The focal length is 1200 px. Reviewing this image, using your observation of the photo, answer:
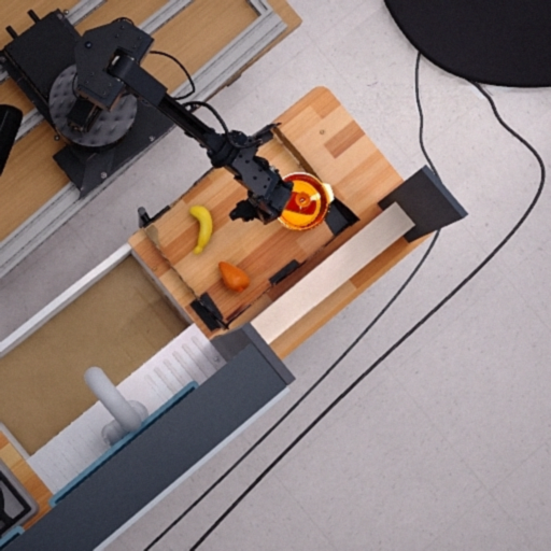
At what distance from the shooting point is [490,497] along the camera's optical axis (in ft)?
7.809

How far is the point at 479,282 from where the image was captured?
2.413 meters

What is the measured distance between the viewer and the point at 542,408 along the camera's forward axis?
240.8 centimetres

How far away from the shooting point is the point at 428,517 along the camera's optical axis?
2363 millimetres

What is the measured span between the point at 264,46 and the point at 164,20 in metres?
0.157

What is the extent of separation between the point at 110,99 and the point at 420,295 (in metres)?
1.119

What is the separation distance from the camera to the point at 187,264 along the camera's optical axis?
1815 mm

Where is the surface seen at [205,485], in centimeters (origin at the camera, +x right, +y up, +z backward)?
(-13.6, -40.6, -231.6)

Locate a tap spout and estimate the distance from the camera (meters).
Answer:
[130, 419], 1.577 meters

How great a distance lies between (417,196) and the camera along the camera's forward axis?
5.203 ft

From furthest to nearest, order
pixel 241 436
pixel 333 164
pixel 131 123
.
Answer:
1. pixel 241 436
2. pixel 333 164
3. pixel 131 123

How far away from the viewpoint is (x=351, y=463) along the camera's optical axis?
235.3 cm

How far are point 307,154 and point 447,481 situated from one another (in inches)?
33.16

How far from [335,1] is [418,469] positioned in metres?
0.951

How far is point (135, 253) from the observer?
6.085ft

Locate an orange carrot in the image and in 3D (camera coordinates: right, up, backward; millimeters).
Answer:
[229, 277], at (-68, -2, -1790)

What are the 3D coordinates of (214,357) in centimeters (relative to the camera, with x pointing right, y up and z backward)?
(-9.2, -12.4, -180.7)

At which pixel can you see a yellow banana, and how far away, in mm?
(203,234), 1806 mm

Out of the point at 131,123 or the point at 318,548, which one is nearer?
the point at 131,123

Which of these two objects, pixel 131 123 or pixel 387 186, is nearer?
pixel 131 123
